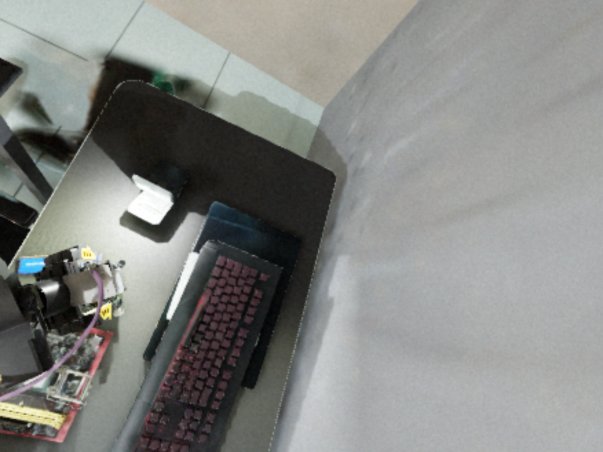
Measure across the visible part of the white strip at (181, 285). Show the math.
Real span ≈ 14.7 cm
Edge pixels: (168, 318), (195, 252)
Apparent span = sqrt((195 - 168)^2 + (318 - 252)^2) = 71 px
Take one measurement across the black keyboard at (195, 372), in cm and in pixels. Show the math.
Real span ≈ 18.6 cm
Edge pixels: (155, 354), (238, 391)
Apparent span = sqrt((238 - 155)^2 + (391 - 354)^2) = 91 px
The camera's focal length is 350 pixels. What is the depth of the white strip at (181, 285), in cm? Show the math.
Depth = focal length * real span / apparent span = 350 * 14.7 / 71 = 72.5 cm
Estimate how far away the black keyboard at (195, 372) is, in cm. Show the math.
Depth = focal length * real span / apparent span = 350 * 18.6 / 91 = 71.5 cm
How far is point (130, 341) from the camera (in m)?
0.721
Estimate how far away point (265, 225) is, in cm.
88.8
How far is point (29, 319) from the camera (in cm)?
44.6
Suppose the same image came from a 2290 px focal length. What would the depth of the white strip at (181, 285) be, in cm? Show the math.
Depth = focal length * real span / apparent span = 2290 * 14.7 / 71 = 474.1 cm
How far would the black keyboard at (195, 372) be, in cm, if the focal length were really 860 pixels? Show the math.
Depth = focal length * real span / apparent span = 860 * 18.6 / 91 = 175.8 cm
